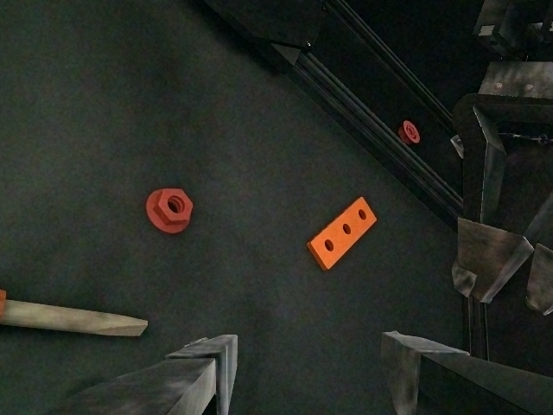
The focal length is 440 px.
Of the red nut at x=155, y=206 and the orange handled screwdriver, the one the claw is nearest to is the orange handled screwdriver.
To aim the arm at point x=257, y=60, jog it 30 mm left and 100 mm up.
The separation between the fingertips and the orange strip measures 292 mm.
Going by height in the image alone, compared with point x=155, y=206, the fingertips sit lower.
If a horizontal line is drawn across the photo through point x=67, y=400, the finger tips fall above it.
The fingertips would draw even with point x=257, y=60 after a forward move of 366 mm.
